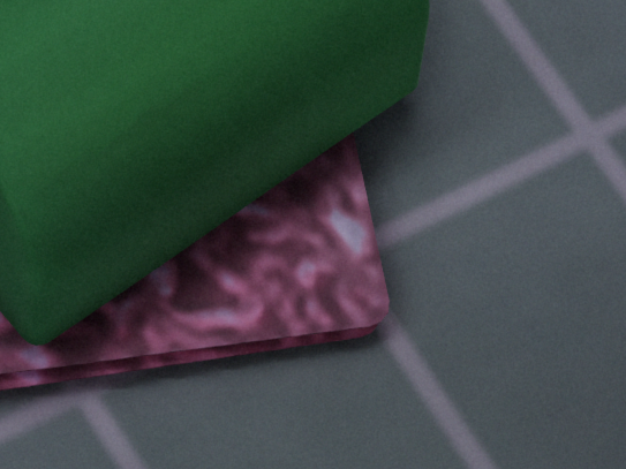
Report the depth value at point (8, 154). Roughly 19.4 in.
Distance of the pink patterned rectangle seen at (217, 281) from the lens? Roughly 20.6 in.
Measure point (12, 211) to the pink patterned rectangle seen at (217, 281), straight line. Roughly 1.5 in.
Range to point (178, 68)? Roughly 19.7 in.
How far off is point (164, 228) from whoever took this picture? Roughly 20.2 in.
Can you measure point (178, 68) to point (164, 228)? Roughly 0.9 in.
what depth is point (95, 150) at Roughly 19.6 in.
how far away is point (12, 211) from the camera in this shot Roughly 19.5 in.
